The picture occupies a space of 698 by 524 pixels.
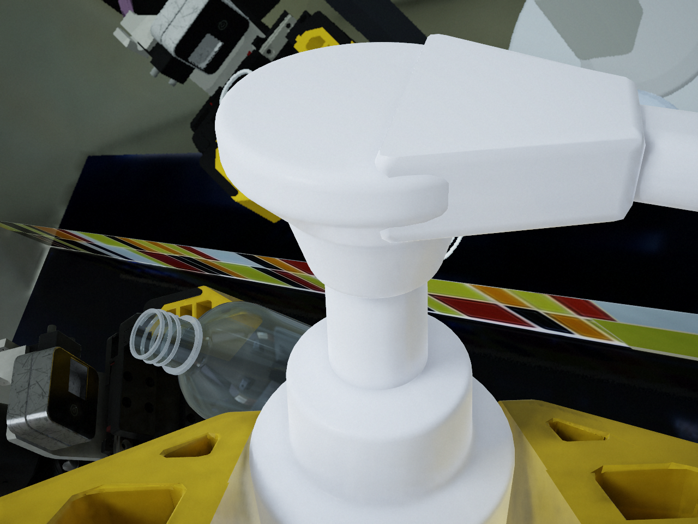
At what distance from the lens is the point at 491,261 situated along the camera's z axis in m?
0.284

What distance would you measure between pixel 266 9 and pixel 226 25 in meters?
0.016

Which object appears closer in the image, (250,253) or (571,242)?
(571,242)

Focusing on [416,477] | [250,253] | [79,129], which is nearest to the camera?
[416,477]

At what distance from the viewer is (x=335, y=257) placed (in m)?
0.059

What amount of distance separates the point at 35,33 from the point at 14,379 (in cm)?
22.2

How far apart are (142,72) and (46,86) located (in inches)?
2.39

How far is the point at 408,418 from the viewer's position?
0.227 feet

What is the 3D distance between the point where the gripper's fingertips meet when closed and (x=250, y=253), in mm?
350

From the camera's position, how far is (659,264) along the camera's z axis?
0.737 ft

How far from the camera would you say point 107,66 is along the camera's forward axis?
8.30 inches

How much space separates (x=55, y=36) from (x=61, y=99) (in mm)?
59

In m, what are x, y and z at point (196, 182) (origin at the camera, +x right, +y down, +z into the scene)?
(-0.064, -0.034, 0.311)

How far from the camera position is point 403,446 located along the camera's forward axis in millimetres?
69

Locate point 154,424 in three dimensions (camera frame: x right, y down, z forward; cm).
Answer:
(-11.2, 9.4, 42.8)

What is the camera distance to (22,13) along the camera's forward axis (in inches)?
7.60

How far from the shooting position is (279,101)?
57 millimetres

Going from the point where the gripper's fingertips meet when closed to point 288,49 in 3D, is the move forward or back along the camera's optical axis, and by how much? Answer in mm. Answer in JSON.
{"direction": "forward", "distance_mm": 66}

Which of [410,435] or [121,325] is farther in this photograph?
[121,325]

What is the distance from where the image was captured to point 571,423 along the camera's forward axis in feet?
0.275

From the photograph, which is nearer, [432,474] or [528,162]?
[528,162]

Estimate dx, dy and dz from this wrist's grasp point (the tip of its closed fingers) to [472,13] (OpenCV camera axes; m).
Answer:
(0.017, -0.066, 0.031)

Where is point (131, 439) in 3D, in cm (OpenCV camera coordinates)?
(-12.5, 10.2, 42.4)

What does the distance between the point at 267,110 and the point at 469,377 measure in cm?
3.4

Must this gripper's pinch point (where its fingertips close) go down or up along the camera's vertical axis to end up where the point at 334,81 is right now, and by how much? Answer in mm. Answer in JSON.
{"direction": "up", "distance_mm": 38}

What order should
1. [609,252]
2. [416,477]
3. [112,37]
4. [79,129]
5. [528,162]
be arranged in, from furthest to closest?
[79,129] > [609,252] > [112,37] > [416,477] > [528,162]

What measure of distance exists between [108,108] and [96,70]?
0.111ft
